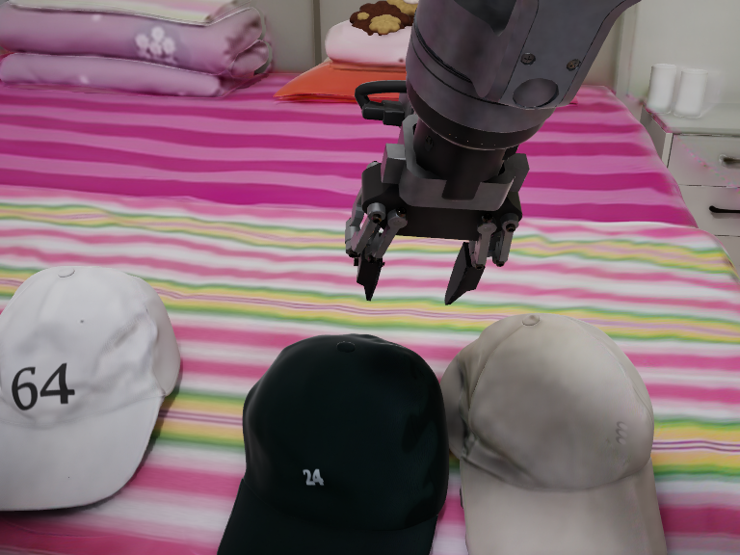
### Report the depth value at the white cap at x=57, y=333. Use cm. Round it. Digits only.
60

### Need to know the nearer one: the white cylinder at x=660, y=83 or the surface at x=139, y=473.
surface at x=139, y=473

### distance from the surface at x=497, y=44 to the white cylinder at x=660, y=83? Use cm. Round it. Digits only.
208

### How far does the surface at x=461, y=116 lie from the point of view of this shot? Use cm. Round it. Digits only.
28

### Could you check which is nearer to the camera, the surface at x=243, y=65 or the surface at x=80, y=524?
surface at x=80, y=524

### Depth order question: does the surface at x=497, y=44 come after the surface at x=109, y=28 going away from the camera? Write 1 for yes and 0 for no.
0

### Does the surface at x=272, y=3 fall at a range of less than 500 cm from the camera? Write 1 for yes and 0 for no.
1

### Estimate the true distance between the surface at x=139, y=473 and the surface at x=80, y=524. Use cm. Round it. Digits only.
6

